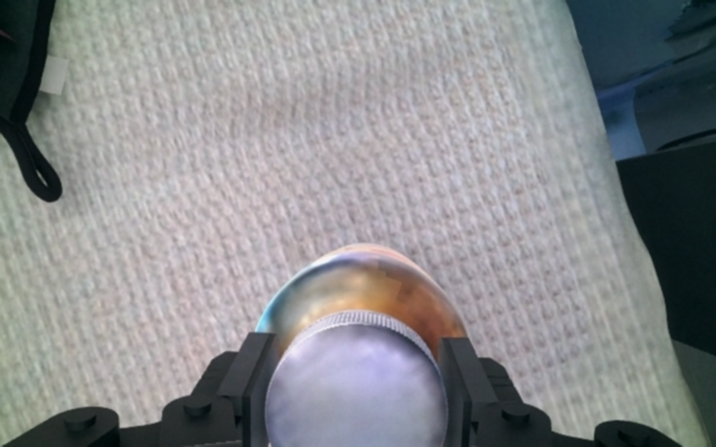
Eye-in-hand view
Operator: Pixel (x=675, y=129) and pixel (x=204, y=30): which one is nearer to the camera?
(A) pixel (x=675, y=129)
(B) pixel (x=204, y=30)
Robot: B
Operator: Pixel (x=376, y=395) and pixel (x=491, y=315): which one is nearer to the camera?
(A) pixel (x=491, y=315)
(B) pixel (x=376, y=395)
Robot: B
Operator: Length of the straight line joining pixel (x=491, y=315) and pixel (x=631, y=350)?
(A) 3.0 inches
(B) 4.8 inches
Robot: A
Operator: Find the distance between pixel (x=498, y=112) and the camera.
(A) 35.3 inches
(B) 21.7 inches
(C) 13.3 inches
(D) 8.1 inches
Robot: C
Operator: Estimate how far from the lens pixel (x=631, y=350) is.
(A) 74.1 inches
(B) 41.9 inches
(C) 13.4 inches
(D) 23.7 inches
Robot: C
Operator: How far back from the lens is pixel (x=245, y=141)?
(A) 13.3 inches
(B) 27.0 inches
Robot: A
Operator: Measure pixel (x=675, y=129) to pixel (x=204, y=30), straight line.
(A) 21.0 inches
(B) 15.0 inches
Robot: A
